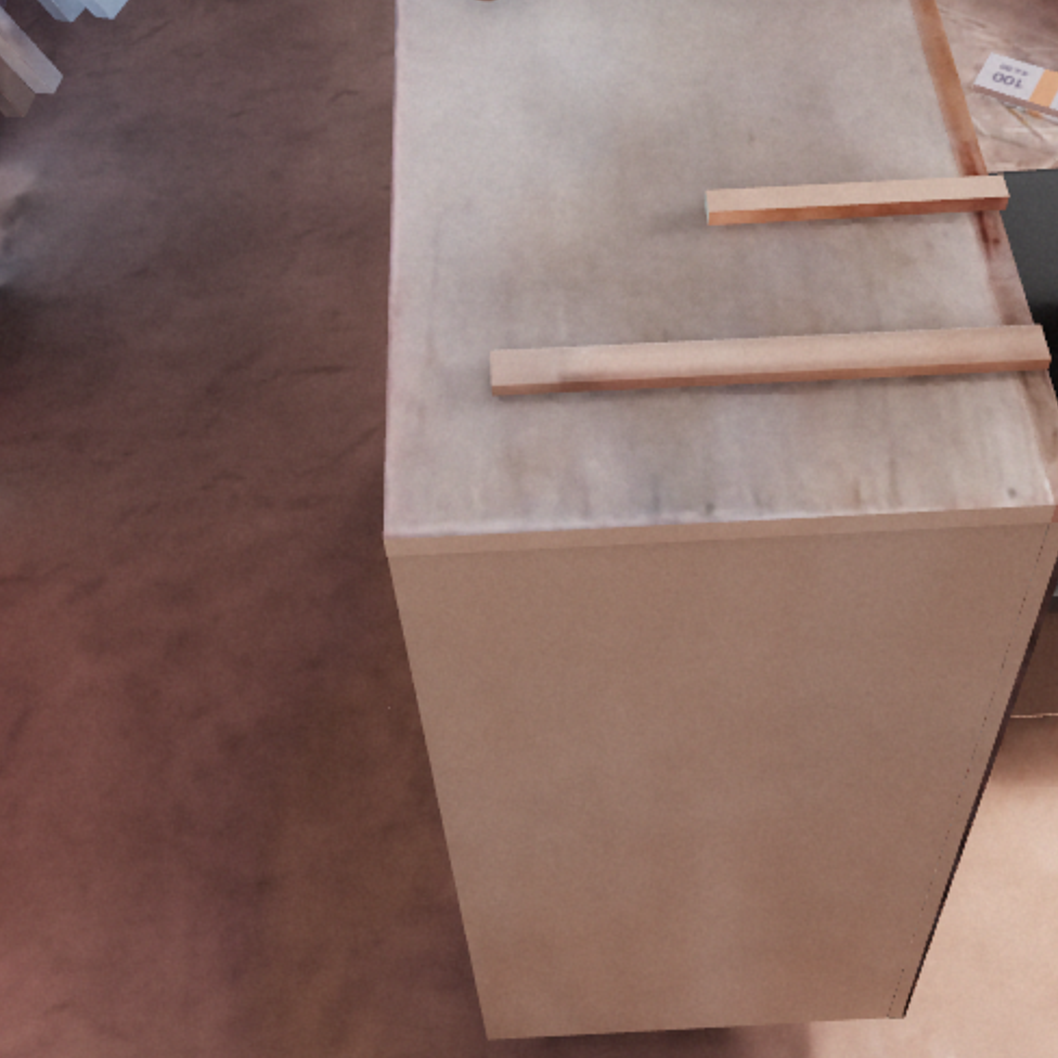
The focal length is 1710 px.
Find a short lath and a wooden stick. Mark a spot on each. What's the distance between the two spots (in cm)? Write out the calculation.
Short lath: pixel (850, 207), depth ≈ 106.9 cm
Wooden stick: pixel (590, 376), depth ≈ 98.7 cm
Gap across the image ≈ 19.5 cm
Depth gap = 106.9 - 98.7 = 8.2 cm
Straight-line distance = √(gap across the image² + depth gap²) = √(19.5² + 8.2²) = 21.2 cm
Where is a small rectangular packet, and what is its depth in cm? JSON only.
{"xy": [1046, 85], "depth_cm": 253.6}
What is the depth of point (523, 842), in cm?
123.9
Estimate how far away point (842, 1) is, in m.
1.22
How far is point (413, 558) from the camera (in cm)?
94.9
